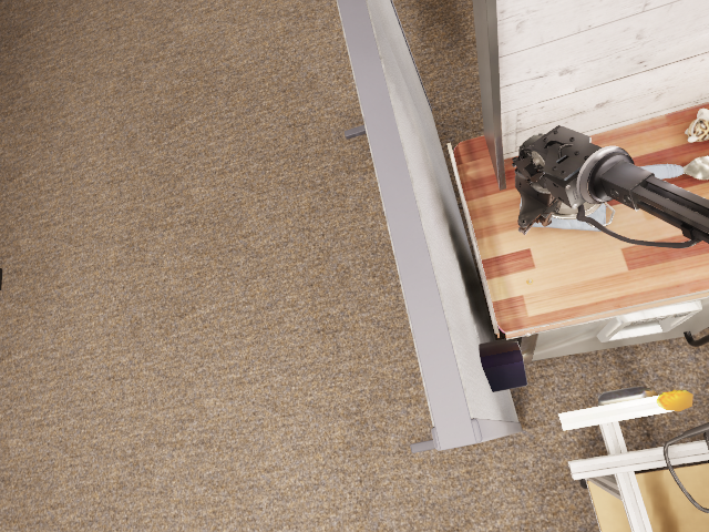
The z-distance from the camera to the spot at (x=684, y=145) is 0.69m.
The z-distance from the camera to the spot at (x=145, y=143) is 1.64m.
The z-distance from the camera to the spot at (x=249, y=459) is 1.27m.
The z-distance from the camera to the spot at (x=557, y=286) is 0.68m.
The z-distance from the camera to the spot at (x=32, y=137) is 1.78m.
